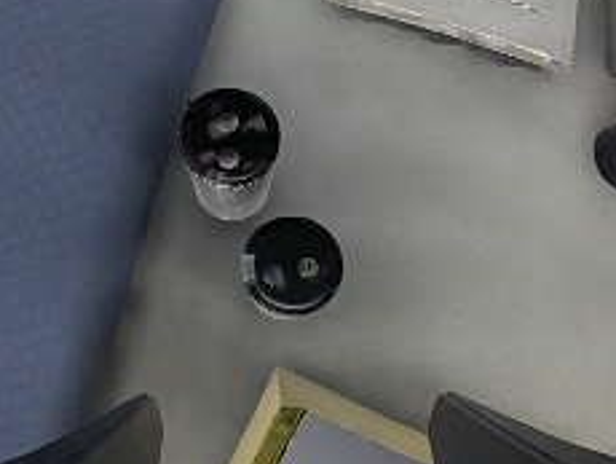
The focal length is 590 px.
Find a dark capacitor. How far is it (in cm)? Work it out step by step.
Position in the image: (279, 282)
Edge pixels: (291, 215), (291, 318)
Size in the image = 318 − 215 = 103 px
Physical size ≈ 2.7 cm
Distance from the camera = focal length × physical size / size in the image = 590 × 2.7 / 103 = 15.5 cm
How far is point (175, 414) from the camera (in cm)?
20.2
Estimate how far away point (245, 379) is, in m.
0.203
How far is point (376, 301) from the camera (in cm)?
20.6
